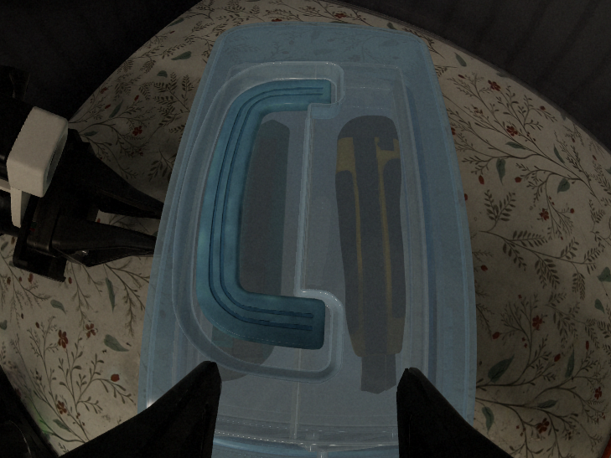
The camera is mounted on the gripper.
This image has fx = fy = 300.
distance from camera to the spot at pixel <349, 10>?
It's roughly 36.7 cm from the lens.
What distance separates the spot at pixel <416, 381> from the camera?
The camera is 7.6 cm from the spot at pixel <416, 381>.
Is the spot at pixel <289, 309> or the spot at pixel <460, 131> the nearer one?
Looks like the spot at pixel <289, 309>.
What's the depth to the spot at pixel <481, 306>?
22.3 cm, roughly.
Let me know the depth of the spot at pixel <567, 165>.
That's 26.6 cm.
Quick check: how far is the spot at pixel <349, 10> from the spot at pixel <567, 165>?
Straight line: 37.6 cm.
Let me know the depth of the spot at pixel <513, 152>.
27.3 cm, roughly.
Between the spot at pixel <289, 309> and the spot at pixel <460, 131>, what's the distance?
28.3 cm or so.
